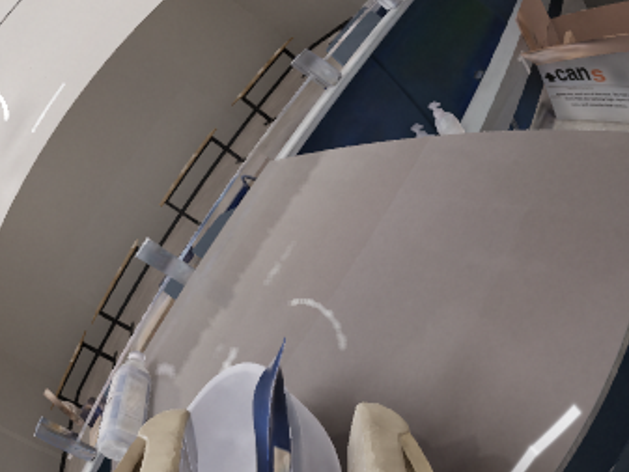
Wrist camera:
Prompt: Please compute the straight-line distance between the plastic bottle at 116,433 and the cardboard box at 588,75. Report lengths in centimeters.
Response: 161.0 cm

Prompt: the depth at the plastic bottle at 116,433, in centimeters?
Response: 34.0 cm

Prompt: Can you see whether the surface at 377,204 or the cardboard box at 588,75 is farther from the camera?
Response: The cardboard box at 588,75

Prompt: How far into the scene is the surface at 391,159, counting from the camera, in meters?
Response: 0.329 m

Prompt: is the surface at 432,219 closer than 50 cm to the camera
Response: Yes

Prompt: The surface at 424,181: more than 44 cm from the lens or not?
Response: No

